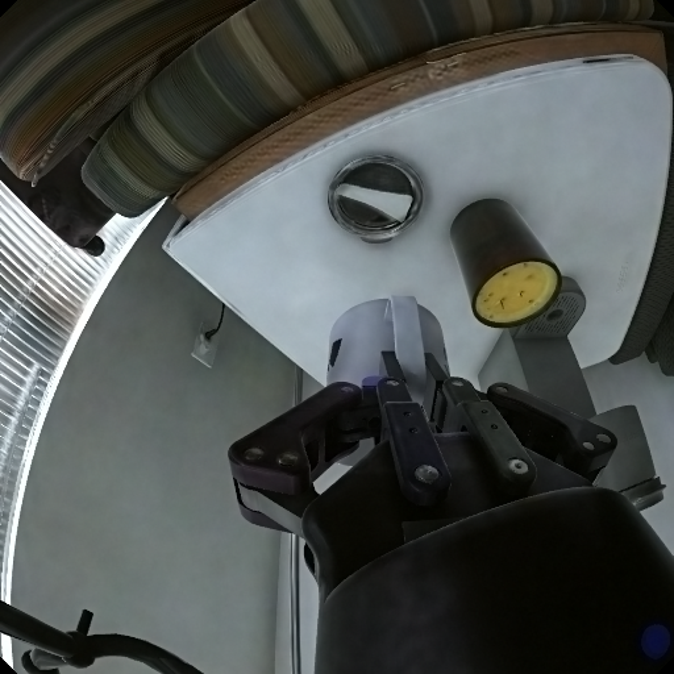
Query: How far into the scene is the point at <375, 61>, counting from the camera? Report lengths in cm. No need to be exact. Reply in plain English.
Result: The point at <375, 61> sits about 22 cm away.
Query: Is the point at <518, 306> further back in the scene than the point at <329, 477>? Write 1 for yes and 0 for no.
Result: 0
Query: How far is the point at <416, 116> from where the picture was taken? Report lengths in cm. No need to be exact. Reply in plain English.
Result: I'd say 22 cm.
